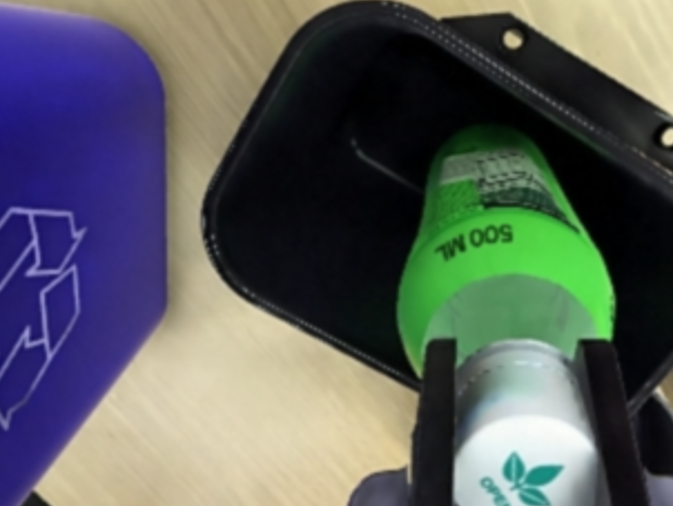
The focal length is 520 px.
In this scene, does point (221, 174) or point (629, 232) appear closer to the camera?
point (221, 174)

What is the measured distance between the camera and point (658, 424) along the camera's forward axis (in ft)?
1.142

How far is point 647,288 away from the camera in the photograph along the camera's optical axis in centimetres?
21.8

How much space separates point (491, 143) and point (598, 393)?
15.2 centimetres

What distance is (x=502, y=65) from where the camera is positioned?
159 mm

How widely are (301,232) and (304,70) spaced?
0.300 ft

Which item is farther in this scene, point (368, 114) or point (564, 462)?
point (368, 114)

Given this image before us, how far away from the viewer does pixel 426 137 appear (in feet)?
1.098

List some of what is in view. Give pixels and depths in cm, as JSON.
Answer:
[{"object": "green tea bottle", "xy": [475, 241], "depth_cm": 13.3}]

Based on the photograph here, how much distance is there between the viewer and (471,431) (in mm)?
97

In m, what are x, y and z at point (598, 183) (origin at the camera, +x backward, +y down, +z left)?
(-0.306, -0.045, -0.172)

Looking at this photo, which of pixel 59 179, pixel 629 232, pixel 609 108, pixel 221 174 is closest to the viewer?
pixel 609 108

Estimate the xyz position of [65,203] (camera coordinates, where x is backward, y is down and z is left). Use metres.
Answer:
(-0.283, -0.027, 0.120)

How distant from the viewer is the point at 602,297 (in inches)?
5.05

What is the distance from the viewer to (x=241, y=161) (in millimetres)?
197

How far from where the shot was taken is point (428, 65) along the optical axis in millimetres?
315

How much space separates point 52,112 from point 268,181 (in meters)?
0.097
